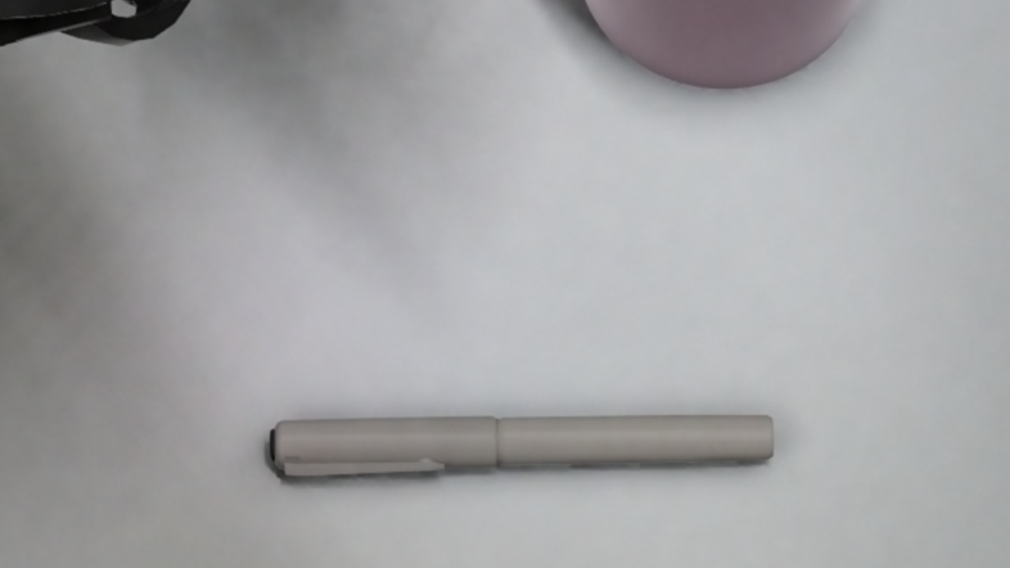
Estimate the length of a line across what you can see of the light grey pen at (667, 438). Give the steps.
True size ≈ 7.6 cm
Edges: (496, 441), (773, 437)
Size in the image = √((773 - 496)² + (441 - 437)²) = 277 px
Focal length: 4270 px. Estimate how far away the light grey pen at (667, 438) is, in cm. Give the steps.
Depth = focal length × true size / size in the image = 4270 × 7.6 / 277 = 117.2 cm
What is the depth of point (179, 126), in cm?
123.3
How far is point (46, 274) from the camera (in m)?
1.217
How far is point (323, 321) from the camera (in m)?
1.208
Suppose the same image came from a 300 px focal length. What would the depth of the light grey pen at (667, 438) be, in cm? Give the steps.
Depth = focal length × true size / size in the image = 300 × 7.6 / 277 = 8.2 cm
